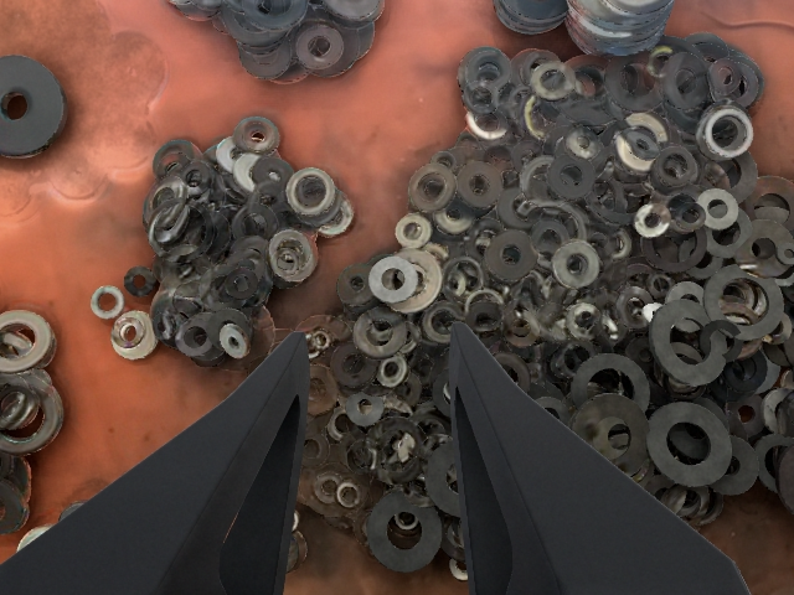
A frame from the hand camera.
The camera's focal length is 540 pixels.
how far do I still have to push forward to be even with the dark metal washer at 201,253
I'd say 5.8 centimeters.
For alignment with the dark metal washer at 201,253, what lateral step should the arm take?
Approximately 6.1 centimeters left.
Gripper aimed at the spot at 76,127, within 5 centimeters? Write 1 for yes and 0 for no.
0
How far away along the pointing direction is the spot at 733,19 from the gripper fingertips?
Looks like 12.8 centimeters.
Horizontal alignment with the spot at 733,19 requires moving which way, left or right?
right
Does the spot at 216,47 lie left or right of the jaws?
Left, I think.
